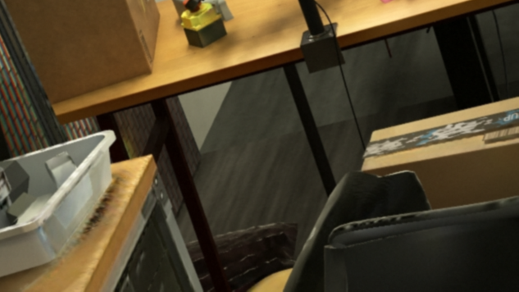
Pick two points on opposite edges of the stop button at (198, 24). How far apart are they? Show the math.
True size ≈ 9.2 cm
Endpoints: (184, 31), (222, 15)
Apparent size = √((222 - 184)² + (31 - 15)²) = 41 px
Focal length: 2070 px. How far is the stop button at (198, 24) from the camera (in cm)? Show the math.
Distance = focal length × true size / apparent size = 2070 × 9.2 / 41 = 464.5 cm
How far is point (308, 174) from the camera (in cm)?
595.3
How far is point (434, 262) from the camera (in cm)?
304.2
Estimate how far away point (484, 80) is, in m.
5.39
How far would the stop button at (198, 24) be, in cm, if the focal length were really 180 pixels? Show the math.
Distance = focal length × true size / apparent size = 180 × 9.2 / 41 = 40.4 cm
